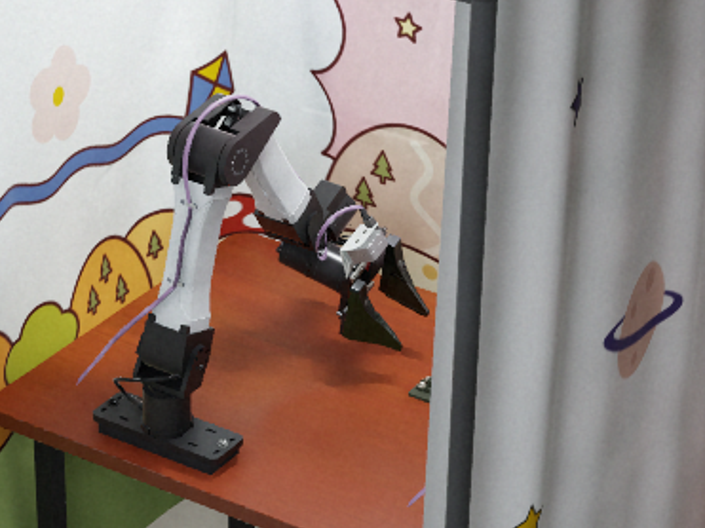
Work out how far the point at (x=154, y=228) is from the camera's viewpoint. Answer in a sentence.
From where the picture was taken, the point at (x=154, y=228) is about 366 centimetres away.
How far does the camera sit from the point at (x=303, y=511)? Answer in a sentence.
Looking through the camera, the point at (x=303, y=511) is about 319 centimetres away.
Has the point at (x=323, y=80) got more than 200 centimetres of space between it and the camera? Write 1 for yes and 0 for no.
1
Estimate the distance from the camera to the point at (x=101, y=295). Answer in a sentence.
The distance from the camera to the point at (x=101, y=295) is 359 centimetres.
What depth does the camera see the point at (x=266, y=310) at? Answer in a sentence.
Seen from the camera, the point at (x=266, y=310) lies at a depth of 363 centimetres.
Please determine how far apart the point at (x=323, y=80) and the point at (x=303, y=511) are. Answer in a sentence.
The real-world distance between the point at (x=323, y=80) and the point at (x=303, y=511) is approximately 72 centimetres.
